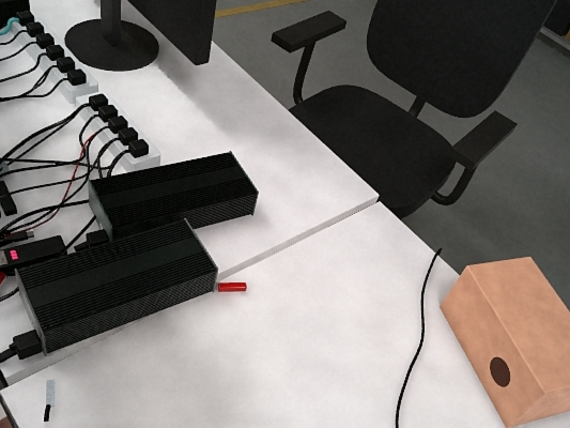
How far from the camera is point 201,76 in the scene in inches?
51.96

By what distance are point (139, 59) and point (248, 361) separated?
2.474 ft

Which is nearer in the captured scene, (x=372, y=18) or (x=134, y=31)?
(x=134, y=31)

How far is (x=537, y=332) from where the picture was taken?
85.2cm

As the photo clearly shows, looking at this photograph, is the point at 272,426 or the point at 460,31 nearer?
the point at 272,426

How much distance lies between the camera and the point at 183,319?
88.4 centimetres

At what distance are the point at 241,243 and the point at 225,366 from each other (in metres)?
0.234

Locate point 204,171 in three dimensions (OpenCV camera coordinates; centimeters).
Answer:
(-13.8, -7.3, 102.4)

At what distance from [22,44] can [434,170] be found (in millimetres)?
1094

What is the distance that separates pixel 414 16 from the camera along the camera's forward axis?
67.00 inches

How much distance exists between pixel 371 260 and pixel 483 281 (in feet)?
0.687

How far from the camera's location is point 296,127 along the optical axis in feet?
4.141

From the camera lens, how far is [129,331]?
0.853m

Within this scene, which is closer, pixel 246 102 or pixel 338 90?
pixel 246 102

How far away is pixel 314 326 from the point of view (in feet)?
3.020

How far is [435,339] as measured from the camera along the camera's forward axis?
950 millimetres

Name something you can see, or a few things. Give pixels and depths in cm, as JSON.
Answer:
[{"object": "light brown box", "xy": [525, 347], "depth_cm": 82.8}, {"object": "power supply", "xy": [139, 289], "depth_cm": 83.4}]

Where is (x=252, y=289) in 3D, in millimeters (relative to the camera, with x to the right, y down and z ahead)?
(-51, 120, 947)
